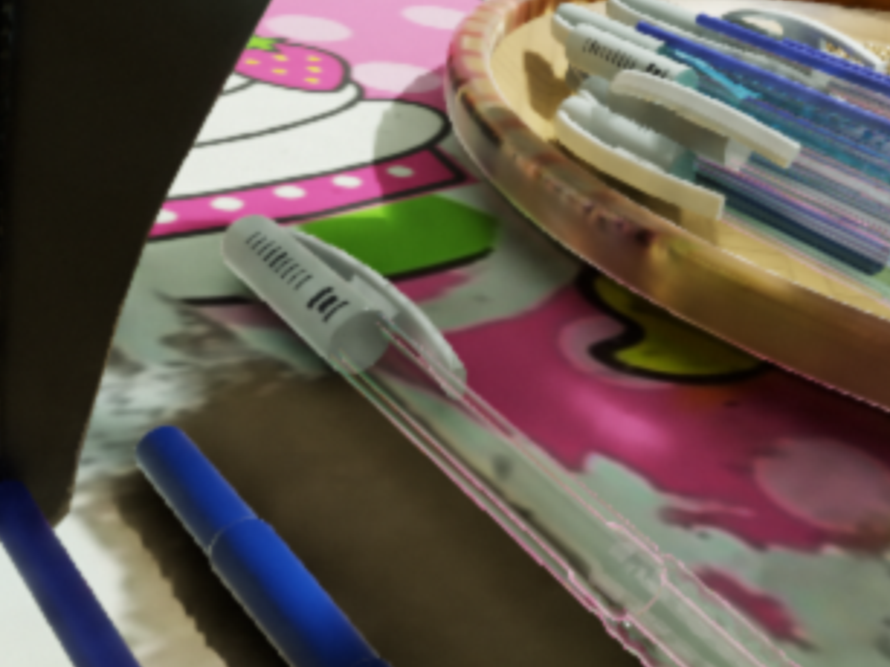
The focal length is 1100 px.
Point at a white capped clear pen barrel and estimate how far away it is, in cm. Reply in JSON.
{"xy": [546, 506], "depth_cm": 12.5}
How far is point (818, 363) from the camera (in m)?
0.157
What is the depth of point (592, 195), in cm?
17.8
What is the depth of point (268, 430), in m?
0.144
